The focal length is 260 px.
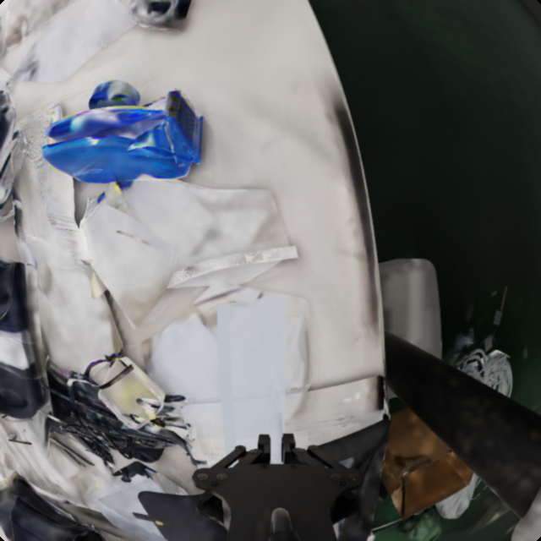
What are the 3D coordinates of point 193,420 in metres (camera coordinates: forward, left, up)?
(0.318, 0.109, -0.213)

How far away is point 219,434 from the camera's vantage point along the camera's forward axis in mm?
321

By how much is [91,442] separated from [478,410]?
25.19 inches

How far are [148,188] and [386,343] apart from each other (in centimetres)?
64.6

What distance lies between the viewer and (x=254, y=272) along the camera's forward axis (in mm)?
322

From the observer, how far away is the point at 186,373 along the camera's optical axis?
324mm

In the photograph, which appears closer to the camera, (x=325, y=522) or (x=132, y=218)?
(x=325, y=522)

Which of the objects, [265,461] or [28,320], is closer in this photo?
[265,461]

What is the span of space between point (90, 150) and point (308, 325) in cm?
35.8

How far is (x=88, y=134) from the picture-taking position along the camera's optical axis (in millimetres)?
275

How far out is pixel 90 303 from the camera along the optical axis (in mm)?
301

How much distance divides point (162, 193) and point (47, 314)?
0.875 ft

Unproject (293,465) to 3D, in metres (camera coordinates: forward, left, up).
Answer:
(0.118, -0.013, -0.109)

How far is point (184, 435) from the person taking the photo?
1.032ft

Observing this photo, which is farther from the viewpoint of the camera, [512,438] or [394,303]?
[394,303]

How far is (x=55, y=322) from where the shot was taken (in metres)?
0.300

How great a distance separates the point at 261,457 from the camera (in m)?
0.137
